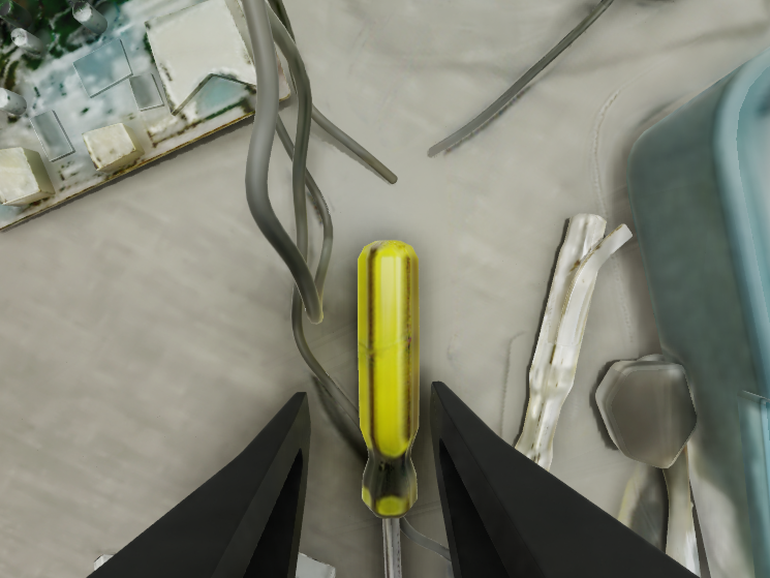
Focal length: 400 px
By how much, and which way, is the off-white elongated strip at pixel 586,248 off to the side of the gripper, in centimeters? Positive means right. +7.1
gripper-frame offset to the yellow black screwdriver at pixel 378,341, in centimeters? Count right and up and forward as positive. [+0.3, +1.2, +1.3]
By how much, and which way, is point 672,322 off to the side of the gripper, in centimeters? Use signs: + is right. +9.9
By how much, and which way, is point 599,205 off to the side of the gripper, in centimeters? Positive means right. +8.1
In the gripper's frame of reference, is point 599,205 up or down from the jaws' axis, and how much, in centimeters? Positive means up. +4.3
